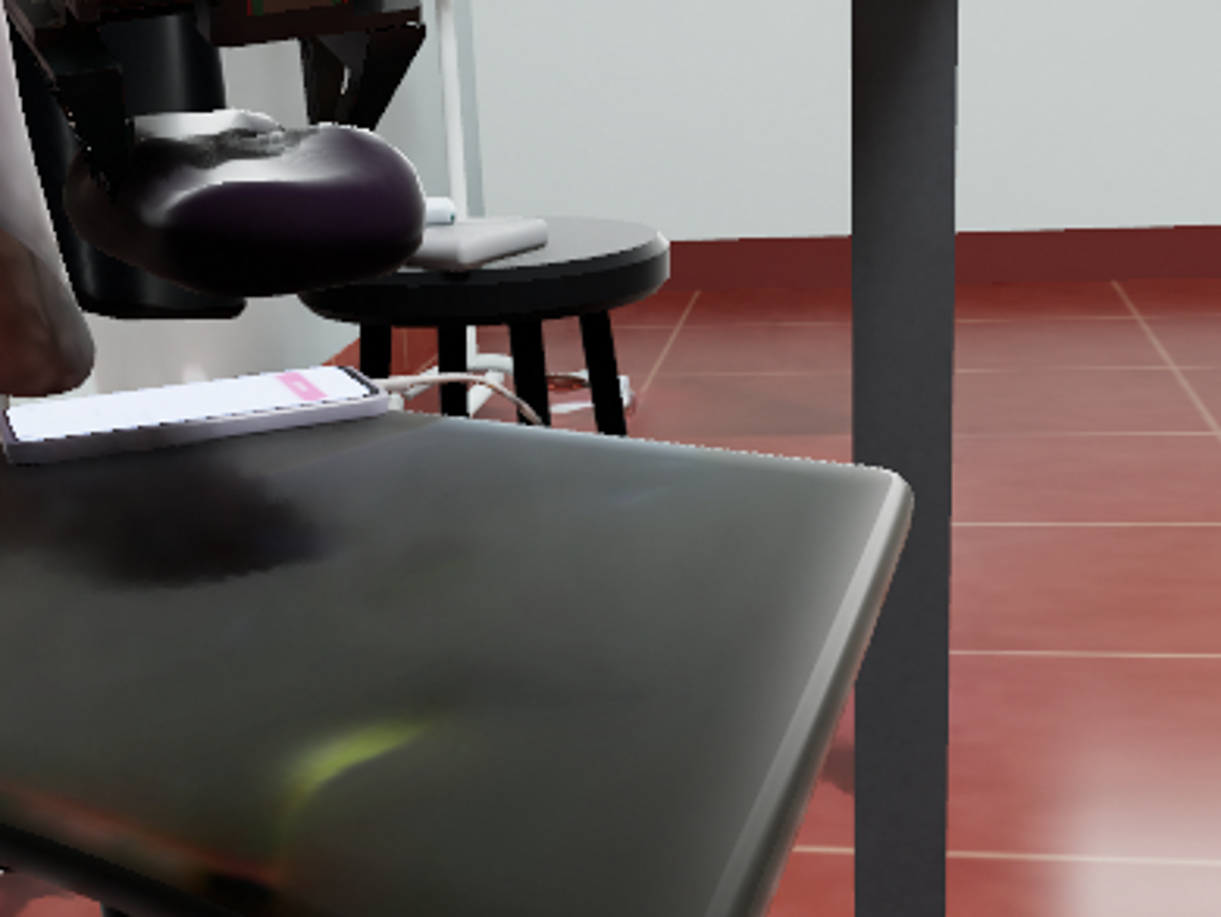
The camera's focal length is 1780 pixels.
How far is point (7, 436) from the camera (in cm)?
73.8
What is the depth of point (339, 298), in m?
1.112
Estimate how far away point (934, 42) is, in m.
0.711
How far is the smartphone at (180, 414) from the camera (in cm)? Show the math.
True size ≈ 16.1 cm
Opposite edges: (0, 439), (378, 387)
Size in pixels = √((378 - 0)² + (439 - 387)²) = 382 px
Depth = focal length · true size / size in pixels = 1780 · 16.1 / 382 = 75.0 cm
